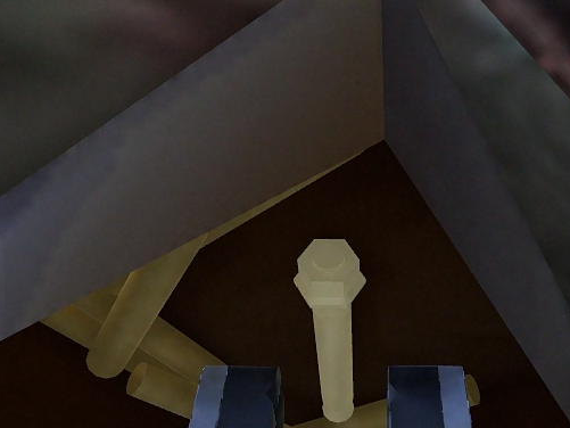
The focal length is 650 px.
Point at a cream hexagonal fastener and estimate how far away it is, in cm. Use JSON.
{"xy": [329, 295], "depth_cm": 12.2}
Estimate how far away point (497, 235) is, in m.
0.099
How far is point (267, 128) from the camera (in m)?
0.076
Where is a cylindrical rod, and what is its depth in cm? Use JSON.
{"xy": [154, 380], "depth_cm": 14.4}
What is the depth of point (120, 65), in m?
0.108
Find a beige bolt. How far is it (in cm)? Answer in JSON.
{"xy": [335, 361], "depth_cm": 14.4}
